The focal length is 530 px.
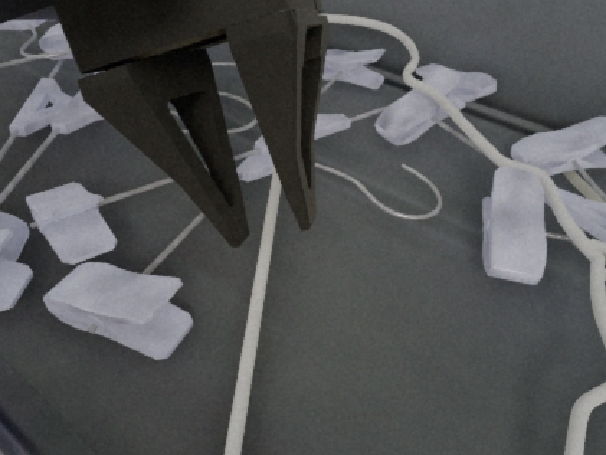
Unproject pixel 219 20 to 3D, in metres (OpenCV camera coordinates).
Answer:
(-0.024, -0.059, 0.151)

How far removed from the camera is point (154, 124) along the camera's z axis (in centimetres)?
16.9

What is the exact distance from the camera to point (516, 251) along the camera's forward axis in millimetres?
205

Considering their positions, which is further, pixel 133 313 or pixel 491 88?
pixel 491 88

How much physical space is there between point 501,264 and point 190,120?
0.135 m

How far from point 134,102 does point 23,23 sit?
0.856 ft

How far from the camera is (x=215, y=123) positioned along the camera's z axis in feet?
0.686

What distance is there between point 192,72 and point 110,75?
0.149ft

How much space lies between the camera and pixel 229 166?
211mm

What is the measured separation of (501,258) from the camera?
204 mm

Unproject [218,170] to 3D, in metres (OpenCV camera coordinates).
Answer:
(-0.033, -0.022, 0.209)

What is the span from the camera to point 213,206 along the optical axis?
0.623 ft

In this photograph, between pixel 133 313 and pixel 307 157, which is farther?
pixel 307 157

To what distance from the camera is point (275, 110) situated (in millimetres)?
165

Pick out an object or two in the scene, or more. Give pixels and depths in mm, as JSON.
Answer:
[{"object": "clip hanger", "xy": [160, 327], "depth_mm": 188}]

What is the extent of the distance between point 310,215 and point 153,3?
0.287 feet

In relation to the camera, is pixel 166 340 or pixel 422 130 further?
pixel 422 130

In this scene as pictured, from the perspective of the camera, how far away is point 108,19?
0.518ft
